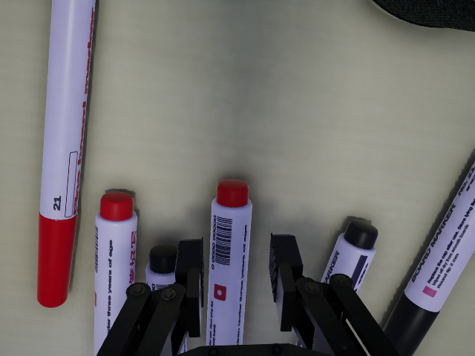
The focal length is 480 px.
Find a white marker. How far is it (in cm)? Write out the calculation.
Pixel: (226, 281)
Edge pixels: (209, 261), (247, 263)
Apparent size = √((247 - 209)² + (263 - 261)²) = 38 px
Real size ≈ 1.7 cm
Distance = focal length × real size / apparent size = 480 × 1.7 / 38 = 21.5 cm
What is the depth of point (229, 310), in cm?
20.9
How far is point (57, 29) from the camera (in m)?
0.169
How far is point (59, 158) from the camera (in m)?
0.184
